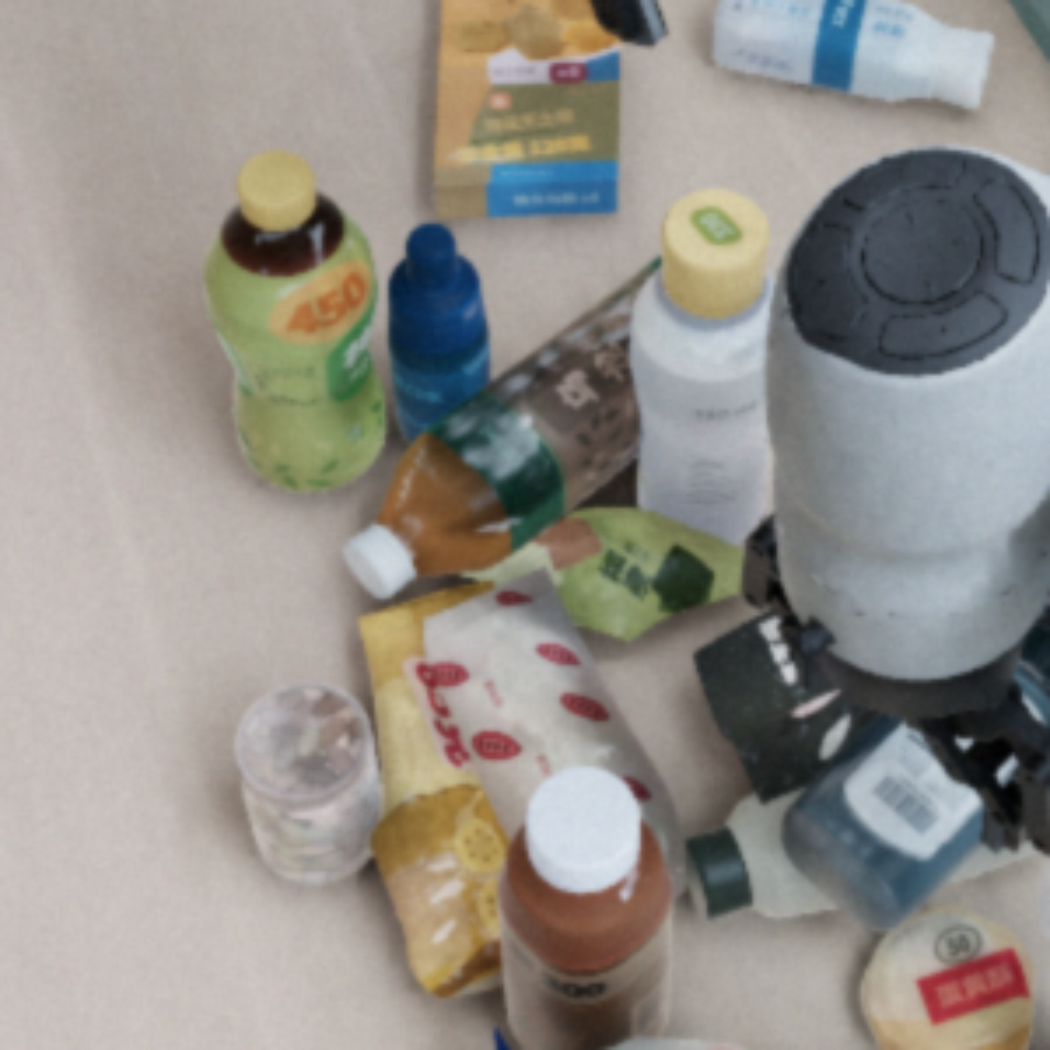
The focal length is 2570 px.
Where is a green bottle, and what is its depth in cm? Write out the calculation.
Position in the image: (264, 302)
Opposite edges: (228, 356), (370, 331)
Apparent size = √((370 − 228)² + (356 − 331)²) = 144 px
True size ≈ 6.0 cm
Distance = focal length × true size / apparent size = 2570 × 6.0 / 144 = 107.1 cm
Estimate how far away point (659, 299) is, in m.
1.028
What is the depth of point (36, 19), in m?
1.328
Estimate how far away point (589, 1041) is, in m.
0.945
